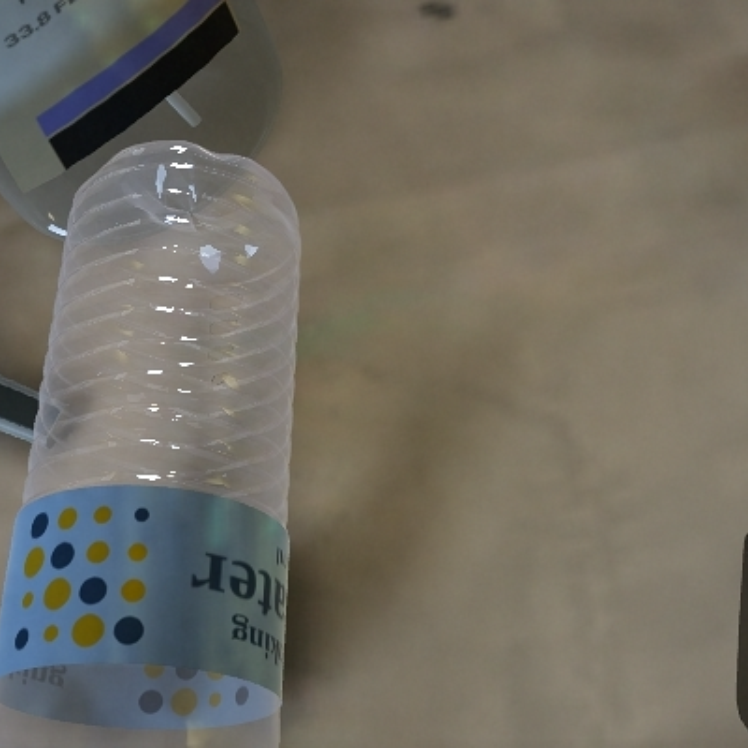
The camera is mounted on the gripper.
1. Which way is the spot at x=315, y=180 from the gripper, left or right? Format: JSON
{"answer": "left"}
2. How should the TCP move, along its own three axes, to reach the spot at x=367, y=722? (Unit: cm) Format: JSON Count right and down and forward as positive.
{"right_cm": -0.5, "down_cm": 8.0, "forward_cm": 12.1}
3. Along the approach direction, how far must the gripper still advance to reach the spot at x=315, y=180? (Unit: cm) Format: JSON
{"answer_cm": 22.0}
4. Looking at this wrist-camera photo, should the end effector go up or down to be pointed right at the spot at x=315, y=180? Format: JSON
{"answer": "up"}
